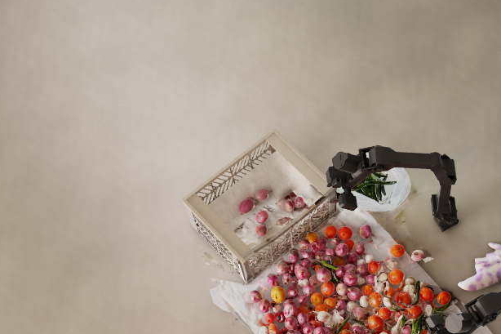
**Estimate depth: the grey plastic basket near <215, 223>. In metres, please. Round it.**
4.3m

**Width of the grey plastic basket near <215, 223> please. In metres, please. Round it.**
0.4m

